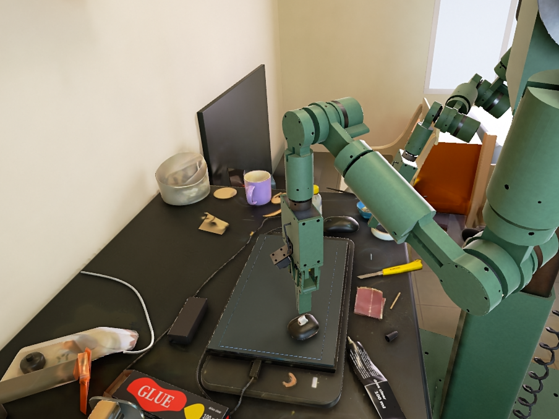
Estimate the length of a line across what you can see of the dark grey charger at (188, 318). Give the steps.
Physical size ≈ 10.6 cm
Endpoints: (176, 342), (199, 297)
Size in the image = √((199 - 176)² + (342 - 297)²) = 51 px
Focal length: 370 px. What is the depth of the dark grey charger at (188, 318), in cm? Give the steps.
Depth = focal length · physical size / size in the image = 370 · 10.6 / 51 = 76.9 cm
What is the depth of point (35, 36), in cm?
82.6
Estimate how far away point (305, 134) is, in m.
0.512
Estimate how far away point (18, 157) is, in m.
0.801
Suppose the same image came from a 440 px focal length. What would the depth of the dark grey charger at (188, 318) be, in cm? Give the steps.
Depth = focal length · physical size / size in the image = 440 · 10.6 / 51 = 91.5 cm
